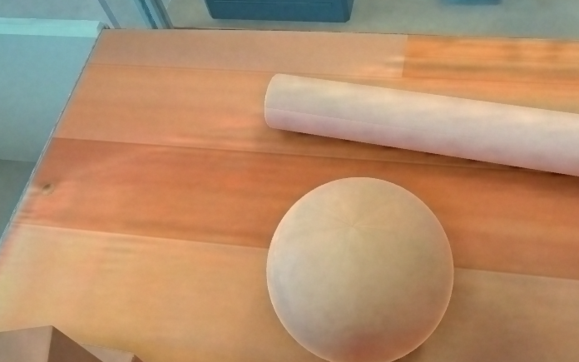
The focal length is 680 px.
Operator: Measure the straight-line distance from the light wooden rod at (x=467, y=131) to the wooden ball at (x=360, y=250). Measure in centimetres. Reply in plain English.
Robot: My estimate is 6 centimetres.
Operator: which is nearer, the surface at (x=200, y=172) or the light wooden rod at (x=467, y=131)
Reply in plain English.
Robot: It's the light wooden rod at (x=467, y=131).
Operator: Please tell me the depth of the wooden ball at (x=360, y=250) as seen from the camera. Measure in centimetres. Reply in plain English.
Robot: I'd estimate 13 centimetres.
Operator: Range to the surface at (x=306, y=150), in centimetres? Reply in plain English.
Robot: Somewhere near 20 centimetres.
